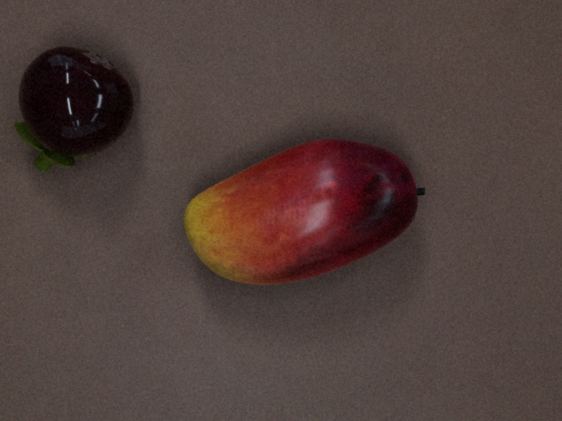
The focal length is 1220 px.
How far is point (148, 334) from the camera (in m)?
0.667
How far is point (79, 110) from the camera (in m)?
0.629
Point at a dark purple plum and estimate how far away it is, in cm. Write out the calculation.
Position in the image: (85, 121)
Edges: (15, 130), (124, 75)
Apparent size = √((124 - 15)² + (130 - 75)²) = 122 px
Actual size ≈ 6.7 cm
Distance from the camera = focal length · actual size / apparent size = 1220 · 6.7 / 122 = 67.0 cm
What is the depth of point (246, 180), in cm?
63.2
